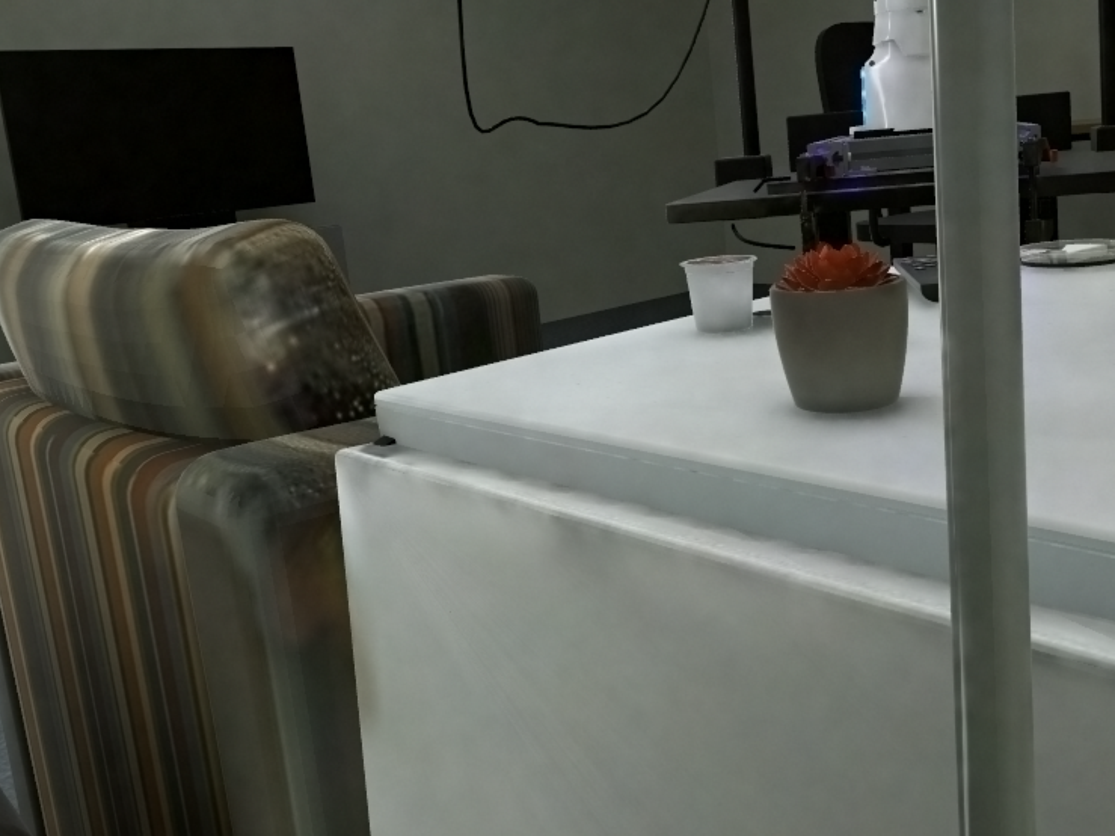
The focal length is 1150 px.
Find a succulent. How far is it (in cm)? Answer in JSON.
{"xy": [866, 310], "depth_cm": 48.6}
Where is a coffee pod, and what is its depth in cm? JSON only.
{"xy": [714, 275], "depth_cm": 71.6}
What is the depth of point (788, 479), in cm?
42.7
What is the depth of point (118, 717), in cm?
92.3
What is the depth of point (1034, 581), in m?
0.36
